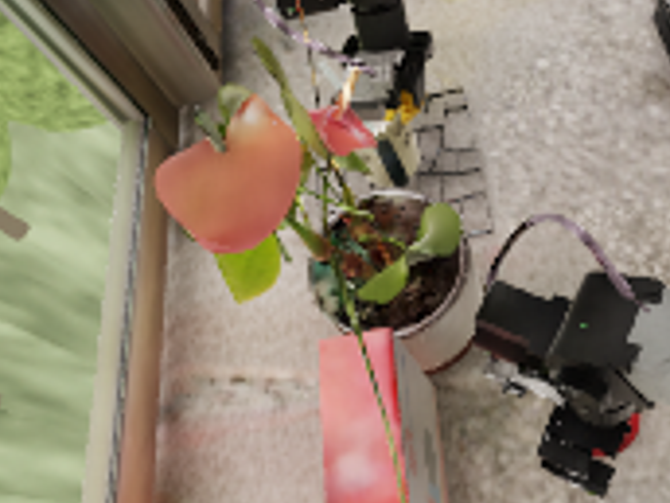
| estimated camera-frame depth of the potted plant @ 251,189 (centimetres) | 38.7 |
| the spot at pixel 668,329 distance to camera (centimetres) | 39.7 |
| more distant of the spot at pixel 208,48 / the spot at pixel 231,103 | spot at pixel 208,48 |
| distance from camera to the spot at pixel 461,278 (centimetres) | 67.3 |
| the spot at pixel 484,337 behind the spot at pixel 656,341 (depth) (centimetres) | 14.6 |
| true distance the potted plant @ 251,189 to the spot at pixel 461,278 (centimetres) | 34.0 |
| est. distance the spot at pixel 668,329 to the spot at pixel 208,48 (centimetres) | 77.5 |
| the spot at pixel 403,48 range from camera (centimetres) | 71.4 |
